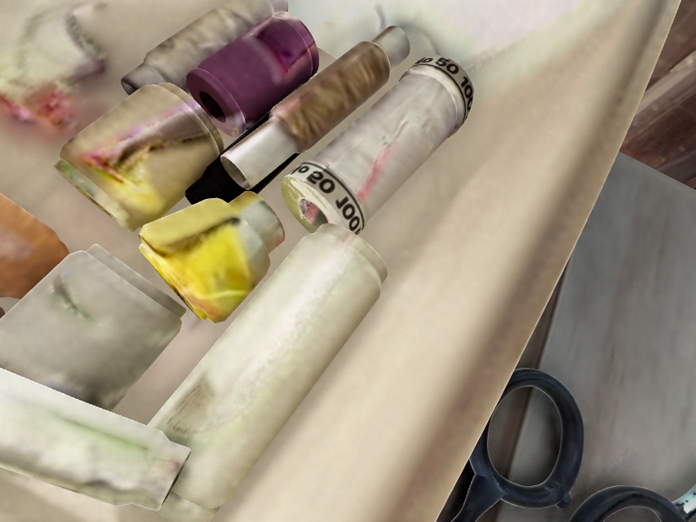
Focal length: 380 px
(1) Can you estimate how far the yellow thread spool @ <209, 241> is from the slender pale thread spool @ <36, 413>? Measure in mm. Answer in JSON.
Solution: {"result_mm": 32}
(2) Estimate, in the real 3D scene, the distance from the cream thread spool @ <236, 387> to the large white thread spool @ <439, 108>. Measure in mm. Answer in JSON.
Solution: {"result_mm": 71}
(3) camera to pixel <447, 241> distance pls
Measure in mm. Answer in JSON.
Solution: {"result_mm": 68}
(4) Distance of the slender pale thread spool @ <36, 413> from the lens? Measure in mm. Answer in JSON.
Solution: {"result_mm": 46}
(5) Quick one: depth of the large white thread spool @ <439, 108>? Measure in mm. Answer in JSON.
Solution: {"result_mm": 86}
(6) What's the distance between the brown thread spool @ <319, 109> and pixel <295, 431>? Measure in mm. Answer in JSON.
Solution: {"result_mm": 63}
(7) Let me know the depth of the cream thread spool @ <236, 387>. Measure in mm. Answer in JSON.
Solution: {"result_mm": 62}
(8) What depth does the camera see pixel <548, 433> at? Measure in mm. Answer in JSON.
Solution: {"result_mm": 88}
